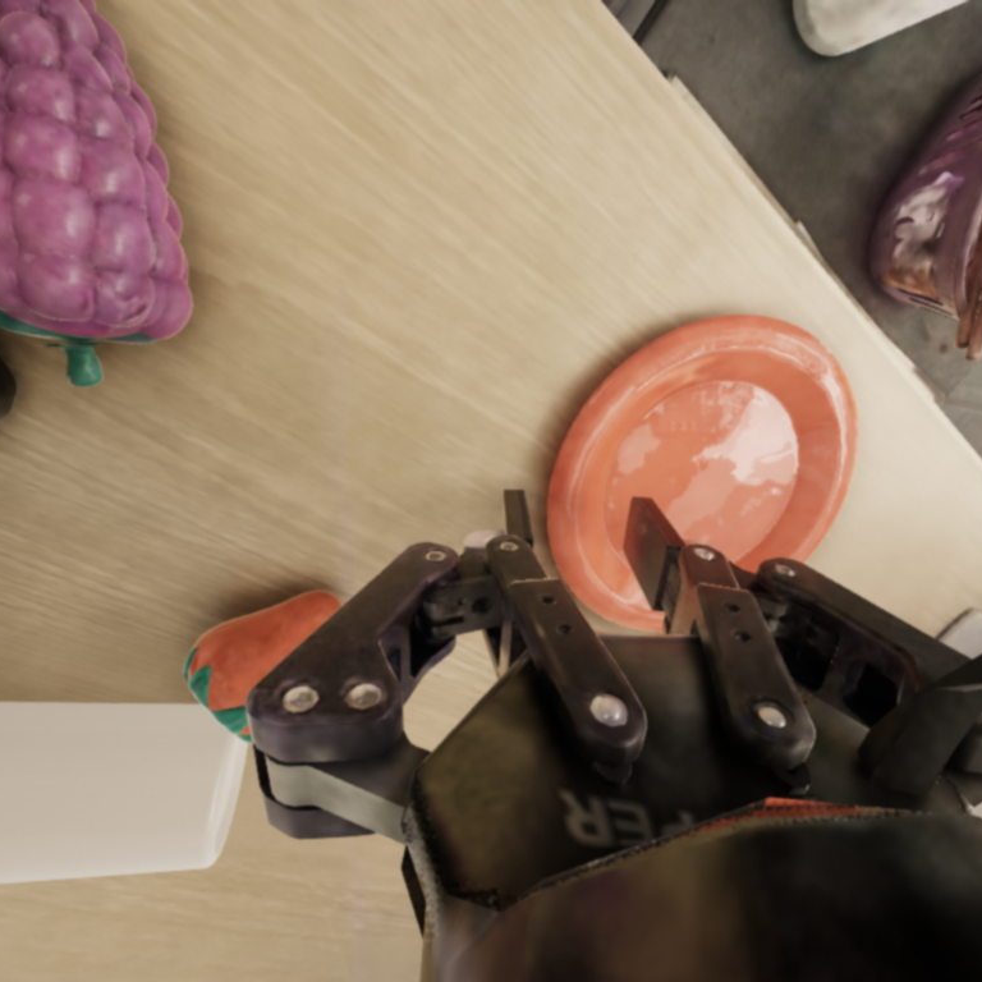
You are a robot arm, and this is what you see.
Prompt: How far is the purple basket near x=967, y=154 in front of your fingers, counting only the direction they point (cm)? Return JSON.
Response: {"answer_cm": 24.8}

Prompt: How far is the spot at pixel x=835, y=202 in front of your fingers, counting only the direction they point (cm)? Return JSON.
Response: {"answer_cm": 23.3}

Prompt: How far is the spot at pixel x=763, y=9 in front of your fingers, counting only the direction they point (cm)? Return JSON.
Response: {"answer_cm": 21.9}

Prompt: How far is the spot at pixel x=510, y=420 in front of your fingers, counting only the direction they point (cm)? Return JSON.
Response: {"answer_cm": 1.6}

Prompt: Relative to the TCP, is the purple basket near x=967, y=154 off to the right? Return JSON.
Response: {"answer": true}

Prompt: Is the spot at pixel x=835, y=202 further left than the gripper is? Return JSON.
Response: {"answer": false}

